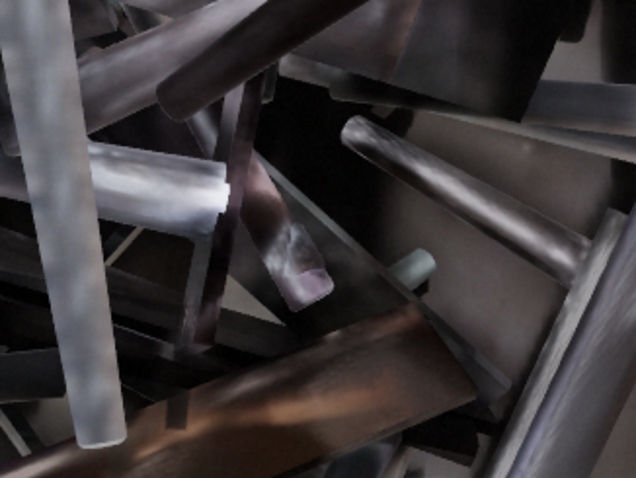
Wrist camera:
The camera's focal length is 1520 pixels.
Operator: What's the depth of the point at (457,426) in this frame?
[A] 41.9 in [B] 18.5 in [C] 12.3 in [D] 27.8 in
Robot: [B]
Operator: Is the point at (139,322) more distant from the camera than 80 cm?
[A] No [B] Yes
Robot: [A]
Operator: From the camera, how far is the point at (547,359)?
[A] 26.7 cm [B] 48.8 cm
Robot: [B]
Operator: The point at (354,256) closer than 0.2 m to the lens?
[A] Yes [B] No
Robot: [B]
